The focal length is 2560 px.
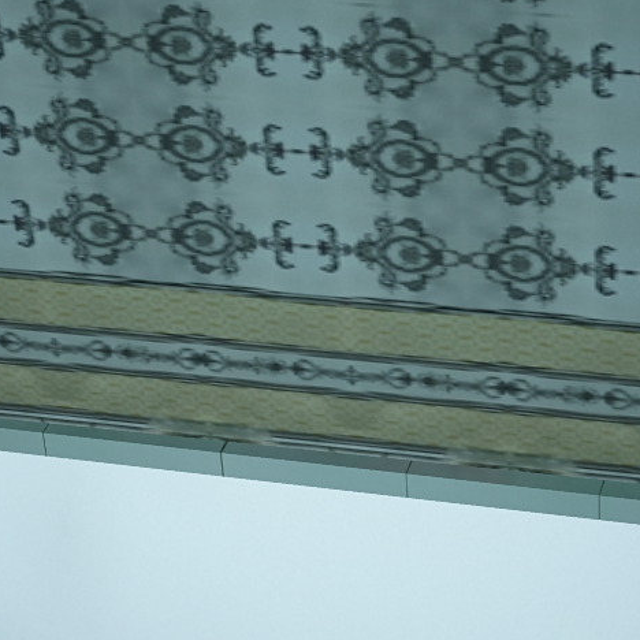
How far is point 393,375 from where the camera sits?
13.652 feet

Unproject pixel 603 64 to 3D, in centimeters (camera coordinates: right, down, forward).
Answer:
(41.5, -37.3, 374.1)

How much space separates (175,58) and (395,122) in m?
0.354

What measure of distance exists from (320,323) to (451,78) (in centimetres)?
52.4

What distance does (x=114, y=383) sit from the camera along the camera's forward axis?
432.6 cm

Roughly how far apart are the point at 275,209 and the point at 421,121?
30.5 cm

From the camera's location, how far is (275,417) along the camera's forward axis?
4.276 meters

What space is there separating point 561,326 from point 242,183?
0.549 m

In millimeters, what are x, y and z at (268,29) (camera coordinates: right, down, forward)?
(-77, -438, 3856)

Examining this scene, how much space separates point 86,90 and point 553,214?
754 millimetres

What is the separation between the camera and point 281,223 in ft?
13.289

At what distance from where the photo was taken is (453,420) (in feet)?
13.715

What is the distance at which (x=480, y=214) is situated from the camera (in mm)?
3942

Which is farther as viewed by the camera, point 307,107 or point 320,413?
point 320,413

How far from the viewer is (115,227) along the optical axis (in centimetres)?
414.1

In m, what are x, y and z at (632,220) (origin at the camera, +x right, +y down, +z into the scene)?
(0.474, -0.150, 3.877)

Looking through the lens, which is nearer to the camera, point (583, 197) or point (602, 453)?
point (583, 197)

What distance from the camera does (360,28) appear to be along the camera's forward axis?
3.813 meters

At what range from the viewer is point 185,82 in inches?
155.48

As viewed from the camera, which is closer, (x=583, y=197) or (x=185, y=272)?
(x=583, y=197)

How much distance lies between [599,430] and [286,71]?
0.780 metres
